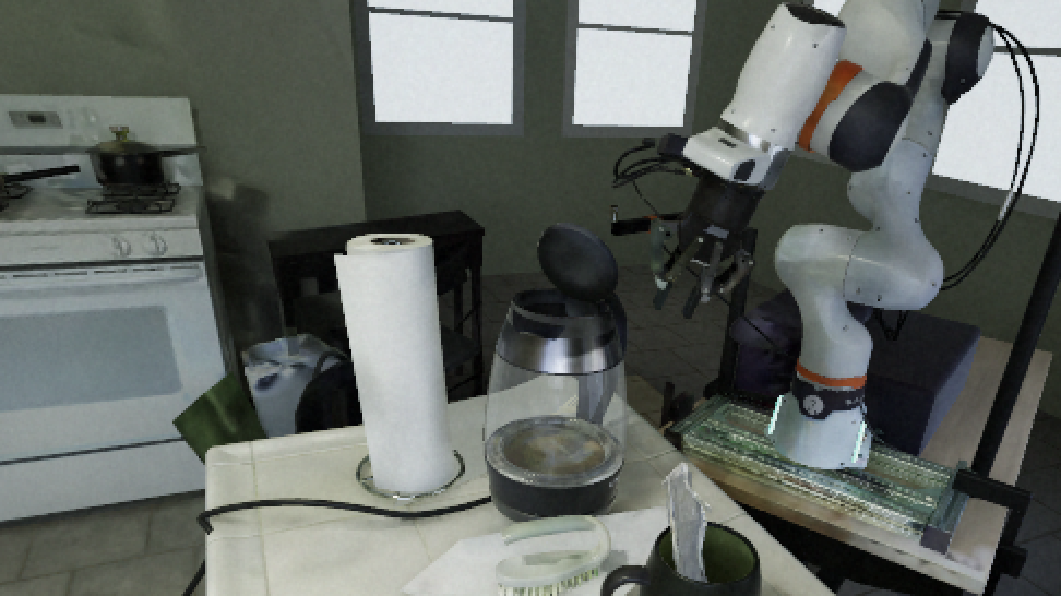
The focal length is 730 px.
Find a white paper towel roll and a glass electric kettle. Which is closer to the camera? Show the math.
White paper towel roll: pixel (398, 391), depth ≈ 78.6 cm
Glass electric kettle: pixel (564, 354), depth ≈ 71.1 cm
Compare the depths: 71.1 < 78.6
Answer: glass electric kettle
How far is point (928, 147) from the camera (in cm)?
112.1
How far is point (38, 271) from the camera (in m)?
1.953
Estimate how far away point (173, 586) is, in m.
2.008
